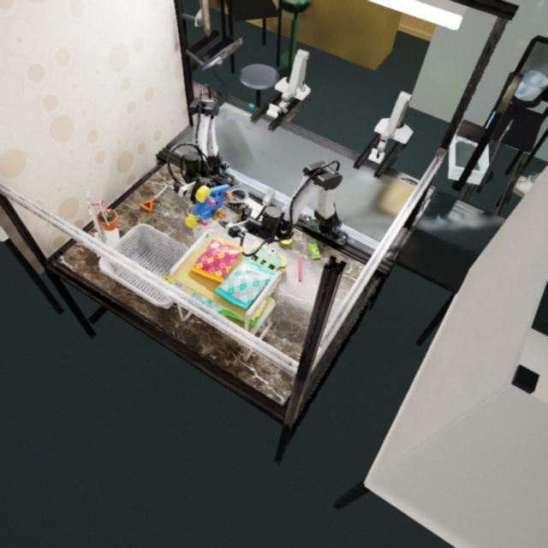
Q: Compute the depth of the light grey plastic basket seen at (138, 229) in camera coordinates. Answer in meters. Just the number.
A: 1.82
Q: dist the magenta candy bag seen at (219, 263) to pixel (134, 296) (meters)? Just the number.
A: 0.52
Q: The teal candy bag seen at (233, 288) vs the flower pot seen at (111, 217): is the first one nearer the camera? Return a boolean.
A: true
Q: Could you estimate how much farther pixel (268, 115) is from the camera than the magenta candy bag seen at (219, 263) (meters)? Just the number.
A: 0.98
